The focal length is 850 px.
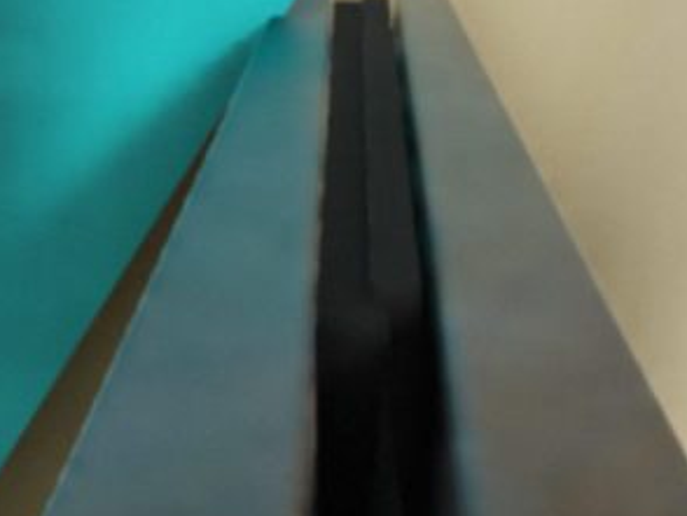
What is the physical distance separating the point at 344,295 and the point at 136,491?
12 millimetres

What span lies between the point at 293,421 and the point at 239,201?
0.01m

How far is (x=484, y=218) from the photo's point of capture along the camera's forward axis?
0.04 m

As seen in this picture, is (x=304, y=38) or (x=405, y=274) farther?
(x=304, y=38)

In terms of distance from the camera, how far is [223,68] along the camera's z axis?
2.40 inches

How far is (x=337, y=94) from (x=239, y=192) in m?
0.01

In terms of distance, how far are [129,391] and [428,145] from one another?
0.02 metres

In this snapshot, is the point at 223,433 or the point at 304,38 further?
the point at 304,38

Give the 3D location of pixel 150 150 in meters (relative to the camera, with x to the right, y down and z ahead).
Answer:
(-0.014, -0.008, 0.061)

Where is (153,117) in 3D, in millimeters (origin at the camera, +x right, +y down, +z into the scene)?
(-14, -10, 61)

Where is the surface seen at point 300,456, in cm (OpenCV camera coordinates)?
(-0.1, 0.6, 2.7)

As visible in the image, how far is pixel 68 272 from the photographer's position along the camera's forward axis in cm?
6.2

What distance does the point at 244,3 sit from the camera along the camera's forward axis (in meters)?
0.06

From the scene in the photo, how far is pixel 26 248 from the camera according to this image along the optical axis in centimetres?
6.1

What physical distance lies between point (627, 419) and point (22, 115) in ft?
0.15

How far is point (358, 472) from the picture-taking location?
0.125 ft

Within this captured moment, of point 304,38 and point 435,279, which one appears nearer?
point 435,279

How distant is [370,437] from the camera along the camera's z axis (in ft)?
0.12

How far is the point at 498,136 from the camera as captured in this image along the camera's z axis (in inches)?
1.78

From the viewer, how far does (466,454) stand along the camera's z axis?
1.06 inches
